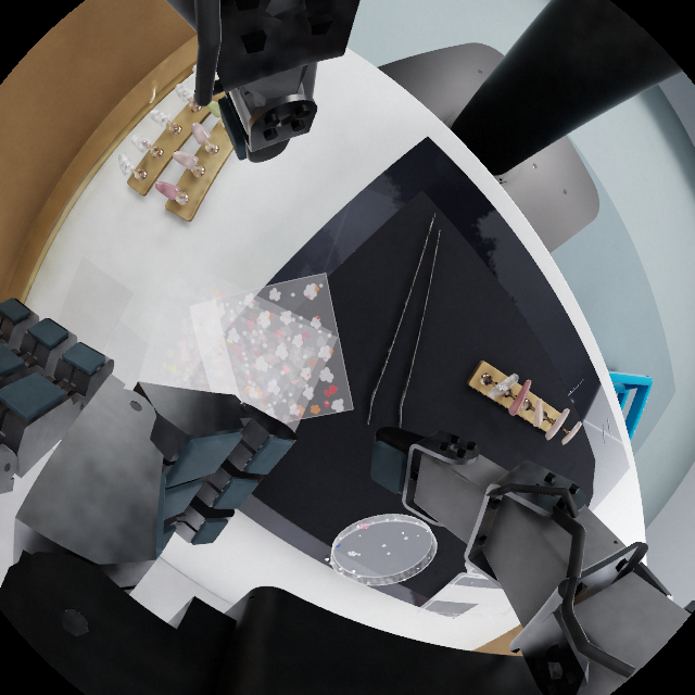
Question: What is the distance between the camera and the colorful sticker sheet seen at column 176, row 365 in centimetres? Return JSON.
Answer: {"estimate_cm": 20.3}

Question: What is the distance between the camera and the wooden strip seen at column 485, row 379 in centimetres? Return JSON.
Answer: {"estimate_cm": 20.5}

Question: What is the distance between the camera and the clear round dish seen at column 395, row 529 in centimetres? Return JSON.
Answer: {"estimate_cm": 23.8}

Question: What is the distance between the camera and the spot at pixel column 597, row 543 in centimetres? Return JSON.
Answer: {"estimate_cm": 5.0}

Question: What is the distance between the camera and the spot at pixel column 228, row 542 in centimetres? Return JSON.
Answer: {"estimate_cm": 23.9}

